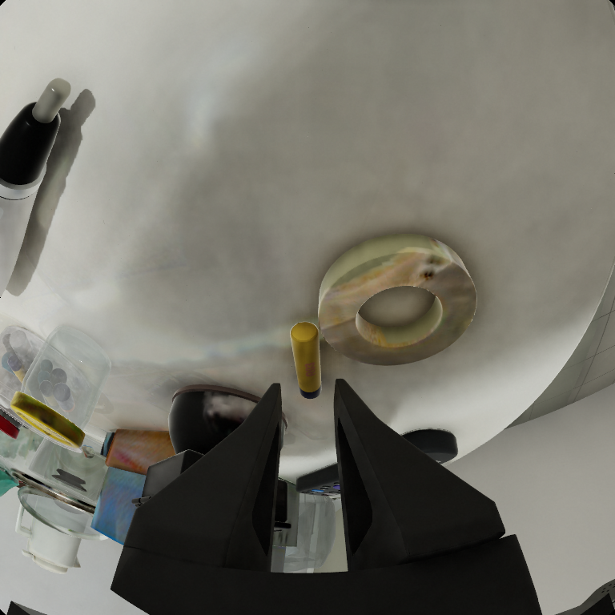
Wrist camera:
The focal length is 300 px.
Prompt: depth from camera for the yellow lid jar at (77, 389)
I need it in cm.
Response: 10.5 centimetres

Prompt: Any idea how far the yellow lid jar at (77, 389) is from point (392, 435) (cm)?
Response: 13.4 centimetres

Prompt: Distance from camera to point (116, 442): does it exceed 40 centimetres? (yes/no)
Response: no

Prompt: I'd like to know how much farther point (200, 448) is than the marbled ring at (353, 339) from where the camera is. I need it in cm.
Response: 3.2 centimetres

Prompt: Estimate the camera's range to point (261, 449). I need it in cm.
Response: 6.6 centimetres

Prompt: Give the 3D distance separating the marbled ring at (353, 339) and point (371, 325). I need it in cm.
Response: 1.1 centimetres

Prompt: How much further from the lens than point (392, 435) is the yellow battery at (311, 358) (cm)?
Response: 3.8 centimetres

